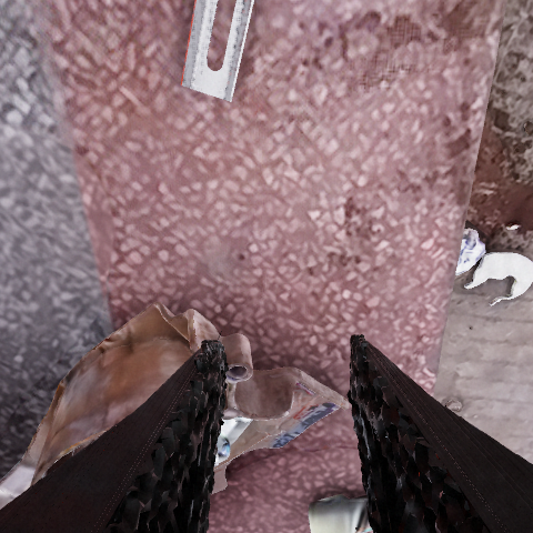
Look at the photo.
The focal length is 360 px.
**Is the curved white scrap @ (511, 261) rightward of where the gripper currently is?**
Yes.

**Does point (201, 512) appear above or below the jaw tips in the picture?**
Below.

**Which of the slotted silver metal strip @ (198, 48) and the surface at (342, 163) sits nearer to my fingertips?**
surface at (342, 163)

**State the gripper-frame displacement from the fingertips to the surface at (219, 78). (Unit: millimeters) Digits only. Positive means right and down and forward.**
[-27, -65, 97]

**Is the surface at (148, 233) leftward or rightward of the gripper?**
left

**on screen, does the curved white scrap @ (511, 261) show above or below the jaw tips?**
Above.

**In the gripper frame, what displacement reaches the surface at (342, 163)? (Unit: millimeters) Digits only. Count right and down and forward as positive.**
[27, -31, 90]

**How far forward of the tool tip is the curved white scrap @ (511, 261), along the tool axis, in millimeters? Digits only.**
236

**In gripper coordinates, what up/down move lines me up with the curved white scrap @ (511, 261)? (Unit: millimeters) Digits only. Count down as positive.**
107

